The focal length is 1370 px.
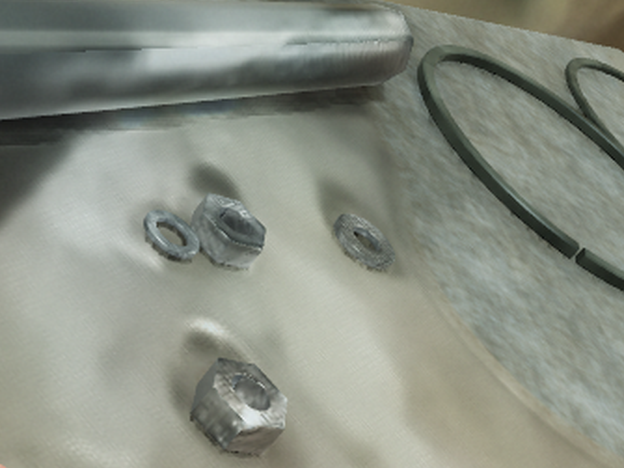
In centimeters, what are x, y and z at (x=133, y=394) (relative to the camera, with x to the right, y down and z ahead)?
(-2.9, 2.6, 21.7)

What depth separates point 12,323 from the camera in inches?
8.34

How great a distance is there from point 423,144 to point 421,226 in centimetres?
4.7

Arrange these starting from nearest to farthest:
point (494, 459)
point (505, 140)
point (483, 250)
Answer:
point (494, 459) < point (483, 250) < point (505, 140)

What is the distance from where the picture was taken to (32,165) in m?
0.249

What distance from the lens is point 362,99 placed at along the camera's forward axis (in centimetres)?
37.3

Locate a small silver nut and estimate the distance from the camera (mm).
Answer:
(243, 418), 217 mm

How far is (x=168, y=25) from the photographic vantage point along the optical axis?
10.88 inches

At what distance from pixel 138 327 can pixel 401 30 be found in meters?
0.162

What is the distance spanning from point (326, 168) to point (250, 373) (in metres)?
0.106

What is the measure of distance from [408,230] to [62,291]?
0.121 m

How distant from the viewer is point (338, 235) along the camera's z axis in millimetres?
300

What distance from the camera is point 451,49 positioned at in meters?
0.439

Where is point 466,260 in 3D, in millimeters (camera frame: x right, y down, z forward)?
(38, 6, 336)

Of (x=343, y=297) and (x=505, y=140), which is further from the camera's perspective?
(x=505, y=140)

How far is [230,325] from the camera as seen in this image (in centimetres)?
24.9

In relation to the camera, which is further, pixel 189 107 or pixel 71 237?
pixel 189 107

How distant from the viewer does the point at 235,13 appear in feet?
0.985
